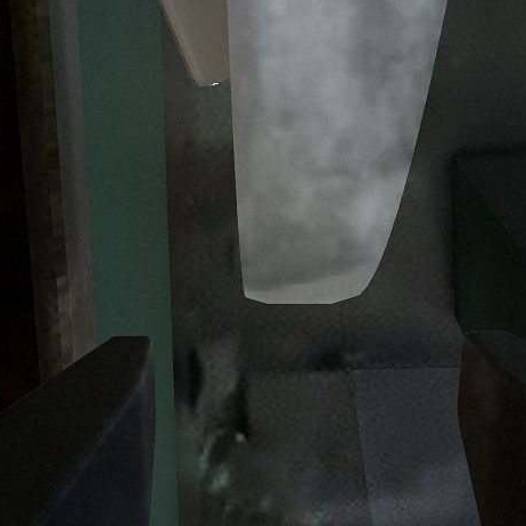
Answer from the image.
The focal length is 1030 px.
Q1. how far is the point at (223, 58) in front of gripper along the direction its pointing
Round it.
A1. 4in

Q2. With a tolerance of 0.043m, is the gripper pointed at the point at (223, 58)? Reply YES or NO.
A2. YES

